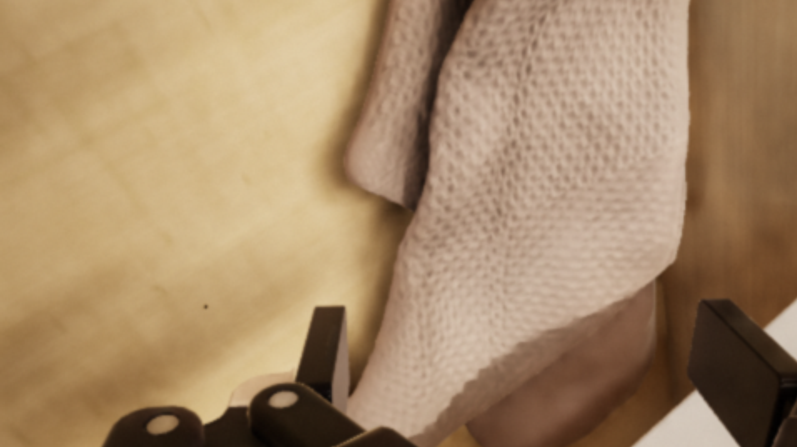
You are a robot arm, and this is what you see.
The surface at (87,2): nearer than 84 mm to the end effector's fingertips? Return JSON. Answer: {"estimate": false}
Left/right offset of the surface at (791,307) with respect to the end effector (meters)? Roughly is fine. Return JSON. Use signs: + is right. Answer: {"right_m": 0.12}
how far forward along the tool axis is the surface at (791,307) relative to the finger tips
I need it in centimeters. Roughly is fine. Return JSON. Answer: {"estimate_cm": 7}
